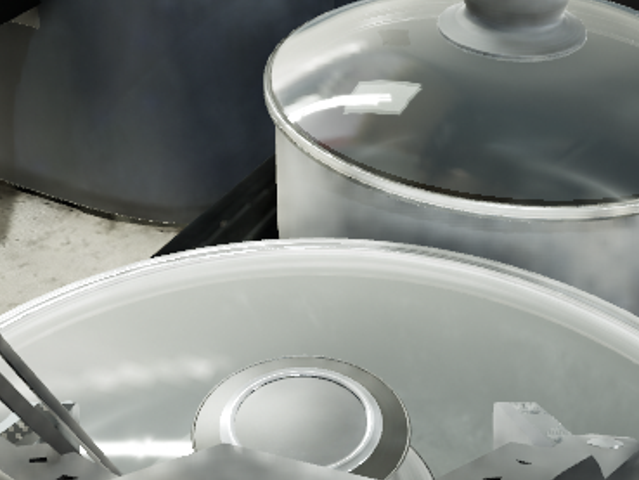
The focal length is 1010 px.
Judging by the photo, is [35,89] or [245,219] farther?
[35,89]

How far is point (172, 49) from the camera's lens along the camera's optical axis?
19.94 inches

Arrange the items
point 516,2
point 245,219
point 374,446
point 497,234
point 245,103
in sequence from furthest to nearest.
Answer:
1. point 245,103
2. point 245,219
3. point 516,2
4. point 497,234
5. point 374,446

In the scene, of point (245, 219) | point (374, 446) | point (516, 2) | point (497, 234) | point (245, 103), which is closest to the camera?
point (374, 446)

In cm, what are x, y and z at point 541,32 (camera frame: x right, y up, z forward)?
(8.2, 7.7, 37.4)

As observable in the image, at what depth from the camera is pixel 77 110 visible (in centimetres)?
54.1

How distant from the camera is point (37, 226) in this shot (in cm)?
58.4

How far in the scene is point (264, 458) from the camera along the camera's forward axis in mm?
64

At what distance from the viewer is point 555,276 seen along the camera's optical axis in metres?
0.347

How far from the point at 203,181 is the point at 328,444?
35.9 cm

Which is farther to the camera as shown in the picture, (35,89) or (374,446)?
(35,89)

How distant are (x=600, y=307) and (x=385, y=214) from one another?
0.081 m

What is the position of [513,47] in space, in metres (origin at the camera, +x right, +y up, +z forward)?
(0.071, 0.071, 0.370)

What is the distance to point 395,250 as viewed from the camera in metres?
0.336

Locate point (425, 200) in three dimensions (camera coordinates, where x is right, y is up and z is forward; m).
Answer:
(0.035, 0.013, 0.332)

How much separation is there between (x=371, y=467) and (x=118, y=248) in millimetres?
389

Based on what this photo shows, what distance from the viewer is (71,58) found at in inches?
20.66

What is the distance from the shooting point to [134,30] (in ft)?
1.651

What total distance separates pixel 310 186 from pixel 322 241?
40mm

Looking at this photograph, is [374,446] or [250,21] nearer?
[374,446]

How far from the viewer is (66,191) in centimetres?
57.8

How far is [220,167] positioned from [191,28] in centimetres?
8.1

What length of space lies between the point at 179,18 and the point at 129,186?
0.346 feet
